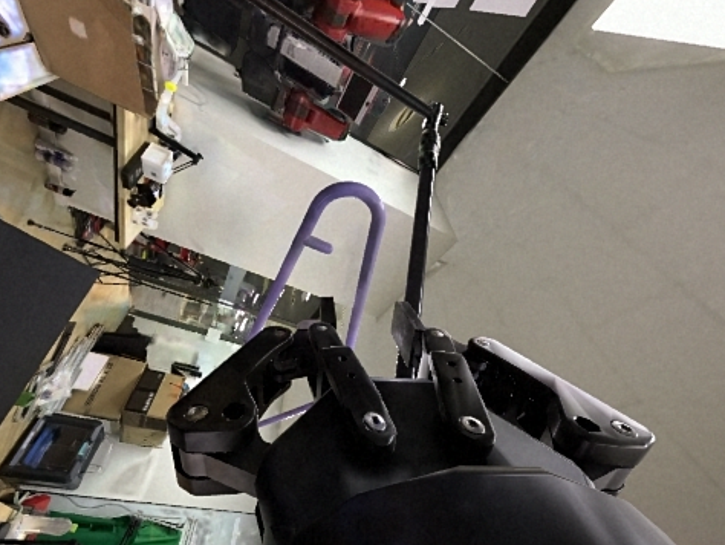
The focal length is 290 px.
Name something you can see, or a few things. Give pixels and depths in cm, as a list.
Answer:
- purple clothes hanger (311, 222): 13.9 cm

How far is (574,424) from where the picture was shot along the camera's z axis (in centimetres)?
8.9

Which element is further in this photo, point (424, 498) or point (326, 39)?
point (326, 39)

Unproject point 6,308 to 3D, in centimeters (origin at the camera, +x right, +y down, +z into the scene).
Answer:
(-74.6, 7.6, 47.5)

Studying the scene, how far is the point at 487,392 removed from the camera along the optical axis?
13.4cm

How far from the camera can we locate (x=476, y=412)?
3.21 inches

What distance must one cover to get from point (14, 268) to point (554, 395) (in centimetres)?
90.6

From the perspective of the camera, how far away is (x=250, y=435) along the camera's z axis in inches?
2.76

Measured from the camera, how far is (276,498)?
0.183ft

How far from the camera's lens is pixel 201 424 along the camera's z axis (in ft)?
0.214

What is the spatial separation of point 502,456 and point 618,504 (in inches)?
1.38

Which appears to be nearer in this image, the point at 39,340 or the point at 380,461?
the point at 380,461

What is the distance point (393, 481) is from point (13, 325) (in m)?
0.853

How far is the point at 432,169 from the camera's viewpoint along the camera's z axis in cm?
46.4

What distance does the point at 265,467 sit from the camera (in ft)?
0.203

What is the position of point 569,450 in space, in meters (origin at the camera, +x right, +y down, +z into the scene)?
(0.057, 0.053, 0.089)

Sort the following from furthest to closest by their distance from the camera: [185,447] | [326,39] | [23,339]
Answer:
[23,339], [326,39], [185,447]

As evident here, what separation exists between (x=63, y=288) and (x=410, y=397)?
0.871 meters
